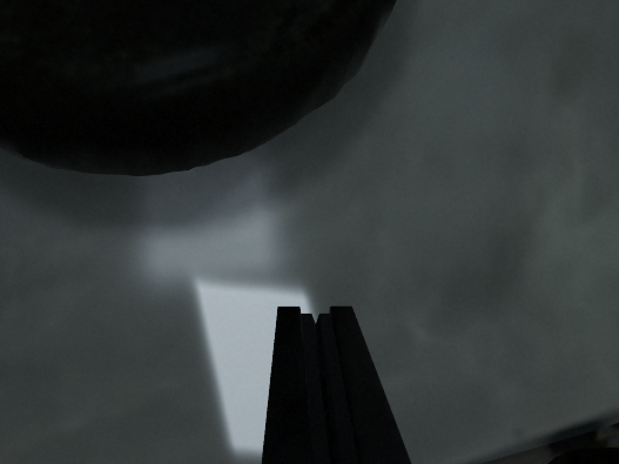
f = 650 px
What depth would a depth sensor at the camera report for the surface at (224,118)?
Approx. 18.0cm
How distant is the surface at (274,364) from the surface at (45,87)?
Approx. 11.5cm
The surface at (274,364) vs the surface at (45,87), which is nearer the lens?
The surface at (274,364)
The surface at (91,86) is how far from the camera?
Approx. 16.9cm
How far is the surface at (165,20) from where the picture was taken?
Approx. 17.5cm
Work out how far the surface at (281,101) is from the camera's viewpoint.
Approx. 18.8cm
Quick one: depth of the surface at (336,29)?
Approx. 18.5cm
